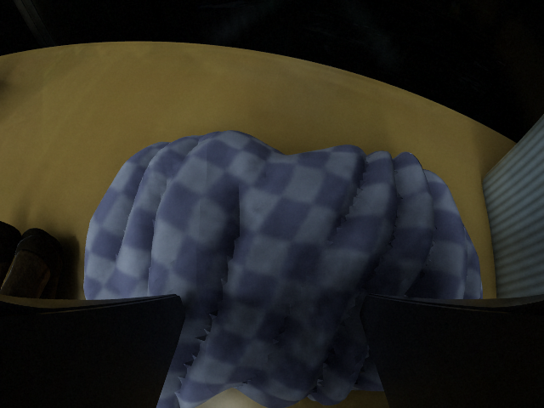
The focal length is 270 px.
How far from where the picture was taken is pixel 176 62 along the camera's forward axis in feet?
0.712

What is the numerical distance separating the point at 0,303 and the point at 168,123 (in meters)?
0.185

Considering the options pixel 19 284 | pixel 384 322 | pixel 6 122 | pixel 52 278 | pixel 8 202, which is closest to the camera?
pixel 384 322

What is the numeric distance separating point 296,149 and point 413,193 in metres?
0.084

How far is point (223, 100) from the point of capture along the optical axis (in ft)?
0.638

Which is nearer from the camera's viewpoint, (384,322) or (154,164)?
(384,322)

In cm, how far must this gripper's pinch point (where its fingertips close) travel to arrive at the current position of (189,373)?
4.8

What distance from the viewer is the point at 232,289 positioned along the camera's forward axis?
108 mm

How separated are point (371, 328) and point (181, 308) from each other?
0.068 m

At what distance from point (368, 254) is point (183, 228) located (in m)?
0.077

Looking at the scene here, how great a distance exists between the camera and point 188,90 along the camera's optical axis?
20.0 centimetres

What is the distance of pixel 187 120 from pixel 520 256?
0.819ft

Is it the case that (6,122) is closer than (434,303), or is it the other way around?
(434,303)

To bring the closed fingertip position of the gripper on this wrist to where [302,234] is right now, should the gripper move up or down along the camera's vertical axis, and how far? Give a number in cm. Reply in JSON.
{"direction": "up", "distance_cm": 2.5}

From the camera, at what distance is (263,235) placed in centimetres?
11.1

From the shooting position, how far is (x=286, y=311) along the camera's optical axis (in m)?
0.108

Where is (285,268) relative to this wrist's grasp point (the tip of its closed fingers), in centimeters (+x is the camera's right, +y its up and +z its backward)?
(0.5, 1.1, -1.5)

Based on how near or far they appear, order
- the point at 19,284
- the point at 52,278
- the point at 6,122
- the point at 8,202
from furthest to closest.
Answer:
the point at 6,122 > the point at 8,202 > the point at 52,278 > the point at 19,284

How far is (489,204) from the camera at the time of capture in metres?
0.155

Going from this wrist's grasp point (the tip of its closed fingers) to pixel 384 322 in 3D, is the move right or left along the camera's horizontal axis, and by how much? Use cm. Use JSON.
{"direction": "right", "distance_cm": 3.4}

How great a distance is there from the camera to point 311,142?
17.9 cm

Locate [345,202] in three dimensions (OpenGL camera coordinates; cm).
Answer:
(3.4, 0.1, -12.2)

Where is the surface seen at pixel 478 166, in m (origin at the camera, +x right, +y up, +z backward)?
(0.170, 0.031, -0.175)

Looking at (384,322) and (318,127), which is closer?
(384,322)

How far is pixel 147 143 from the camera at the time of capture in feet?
0.589

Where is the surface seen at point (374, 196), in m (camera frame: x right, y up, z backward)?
(0.046, 0.003, -0.114)

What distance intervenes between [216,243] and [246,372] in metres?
0.057
